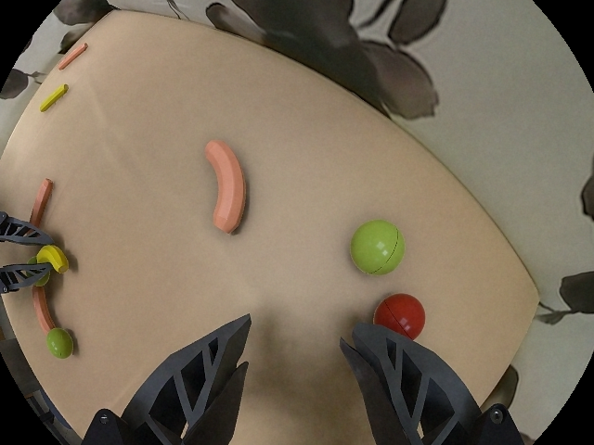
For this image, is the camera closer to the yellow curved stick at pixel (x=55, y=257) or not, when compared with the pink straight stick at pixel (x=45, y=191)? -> yes
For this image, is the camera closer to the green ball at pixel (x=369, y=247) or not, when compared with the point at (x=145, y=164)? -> yes
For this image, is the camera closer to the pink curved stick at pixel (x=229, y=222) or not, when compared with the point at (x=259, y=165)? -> yes
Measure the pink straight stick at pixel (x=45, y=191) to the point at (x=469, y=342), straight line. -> 47.2 cm
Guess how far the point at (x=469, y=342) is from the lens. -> 13.5 cm
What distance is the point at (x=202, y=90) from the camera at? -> 16.5 cm
